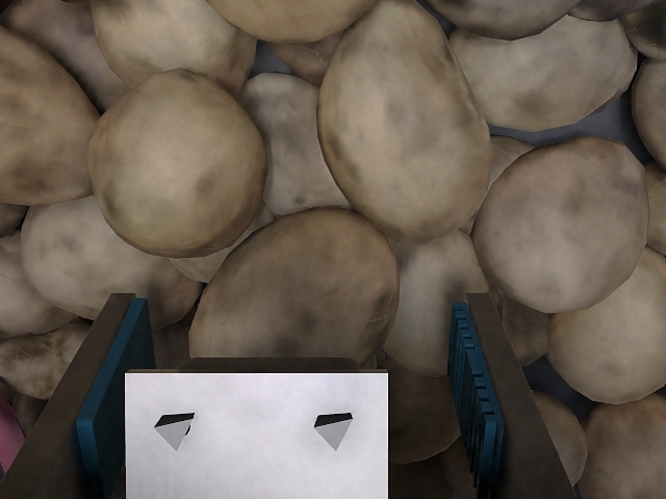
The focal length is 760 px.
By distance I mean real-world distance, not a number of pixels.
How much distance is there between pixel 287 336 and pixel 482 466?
5.5 cm

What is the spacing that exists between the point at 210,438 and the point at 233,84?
0.132 m

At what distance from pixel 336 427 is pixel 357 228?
0.118 m

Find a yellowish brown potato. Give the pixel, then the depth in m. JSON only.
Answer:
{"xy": [174, 141], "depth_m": 0.165}

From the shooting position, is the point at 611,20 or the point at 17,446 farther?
the point at 17,446

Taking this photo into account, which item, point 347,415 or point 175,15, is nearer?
point 347,415

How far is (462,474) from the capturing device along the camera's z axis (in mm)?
257

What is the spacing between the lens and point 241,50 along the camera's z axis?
0.619 feet

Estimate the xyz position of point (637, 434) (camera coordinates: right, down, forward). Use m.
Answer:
(0.099, 0.060, 0.246)

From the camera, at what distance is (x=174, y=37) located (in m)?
0.175

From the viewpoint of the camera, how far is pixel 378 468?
0.078 m

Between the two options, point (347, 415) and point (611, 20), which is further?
point (611, 20)

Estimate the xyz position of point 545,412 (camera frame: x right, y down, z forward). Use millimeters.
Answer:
(68, 52, 243)

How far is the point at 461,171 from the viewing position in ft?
0.598

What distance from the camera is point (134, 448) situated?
78 millimetres

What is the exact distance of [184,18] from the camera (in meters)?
0.173

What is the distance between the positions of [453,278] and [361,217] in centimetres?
3.7

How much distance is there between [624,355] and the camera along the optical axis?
0.747 ft
